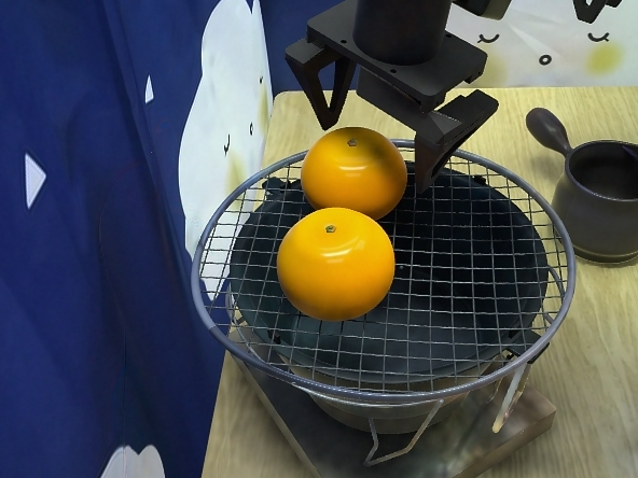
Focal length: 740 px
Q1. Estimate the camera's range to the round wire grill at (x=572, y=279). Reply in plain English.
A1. 48.3 centimetres.

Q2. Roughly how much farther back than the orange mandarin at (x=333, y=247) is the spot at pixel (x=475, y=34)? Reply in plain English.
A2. Around 48.0 centimetres deeper.

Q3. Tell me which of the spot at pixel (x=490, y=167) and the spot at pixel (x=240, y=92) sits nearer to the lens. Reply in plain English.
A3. The spot at pixel (x=490, y=167).

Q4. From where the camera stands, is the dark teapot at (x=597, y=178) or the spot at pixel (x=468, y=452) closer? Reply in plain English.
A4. The spot at pixel (x=468, y=452) is nearer.

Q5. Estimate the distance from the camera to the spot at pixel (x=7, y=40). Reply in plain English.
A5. Estimated at 33.5 centimetres.

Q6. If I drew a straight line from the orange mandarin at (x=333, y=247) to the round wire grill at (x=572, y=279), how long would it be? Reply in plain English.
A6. ~16.5 centimetres

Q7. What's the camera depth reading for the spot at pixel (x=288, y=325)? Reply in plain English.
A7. Somewhere near 60.3 centimetres.

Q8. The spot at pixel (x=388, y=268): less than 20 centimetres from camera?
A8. no

